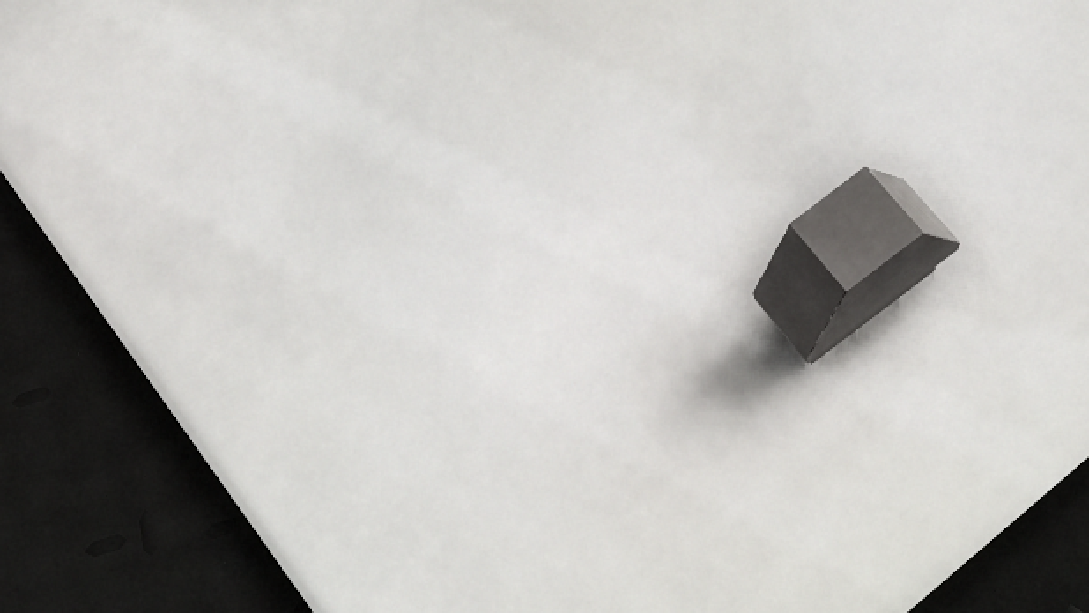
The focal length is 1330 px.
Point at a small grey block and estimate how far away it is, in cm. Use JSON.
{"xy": [809, 293], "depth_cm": 13.9}
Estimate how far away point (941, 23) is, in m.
0.165
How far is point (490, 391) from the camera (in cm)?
16.4
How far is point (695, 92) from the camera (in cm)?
16.9
